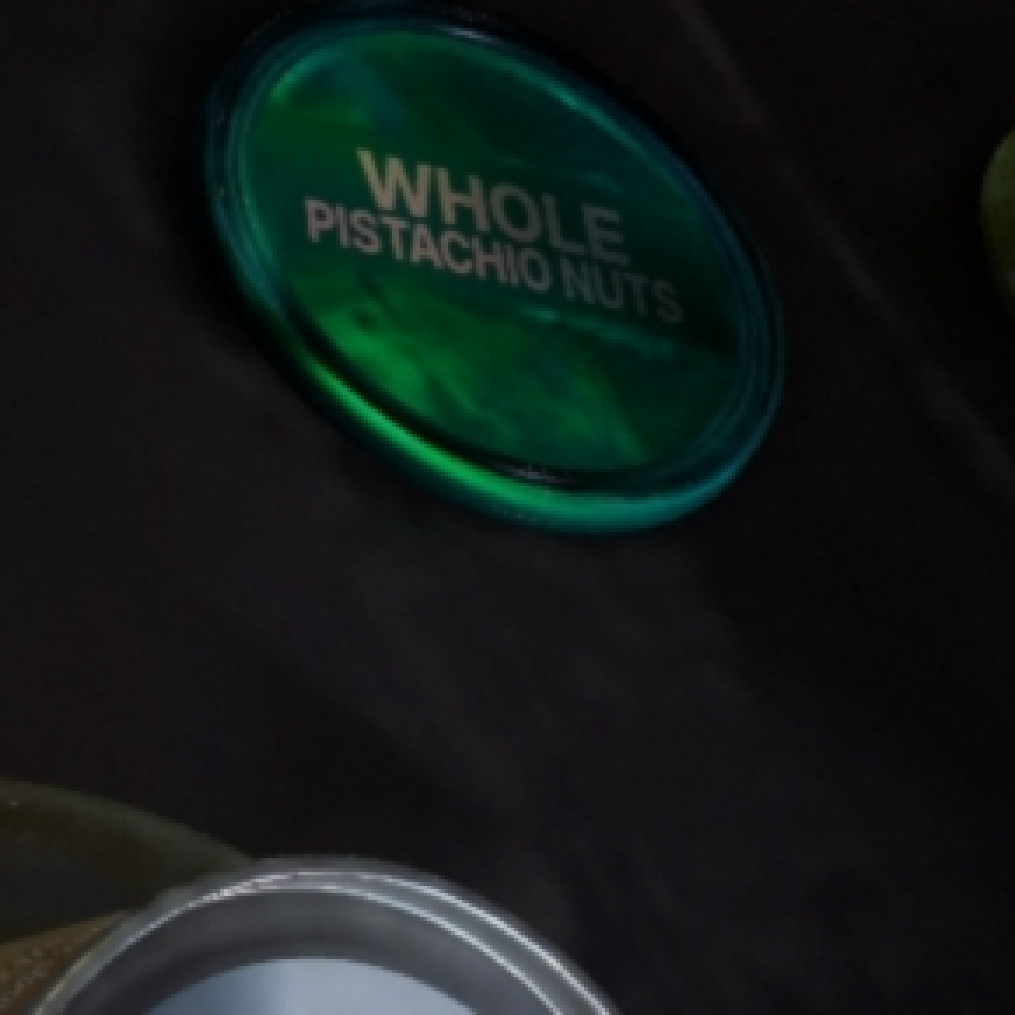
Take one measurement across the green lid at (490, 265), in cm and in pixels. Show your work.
True size ~ 8.9 cm
Opposite edges: (225, 66), (748, 459)
Apparent size = sqrt((748 - 225)**2 + (459 - 66)**2) = 654 px
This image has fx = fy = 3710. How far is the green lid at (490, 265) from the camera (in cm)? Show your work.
Distance from the camera = focal length * true size / apparent size = 3710 * 8.9 / 654 = 50.5 cm
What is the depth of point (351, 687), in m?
0.45
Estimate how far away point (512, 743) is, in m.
0.46
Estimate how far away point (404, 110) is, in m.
0.52
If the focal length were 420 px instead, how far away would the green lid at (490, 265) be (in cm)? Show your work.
Distance from the camera = focal length * true size / apparent size = 420 * 8.9 / 654 = 5.7 cm
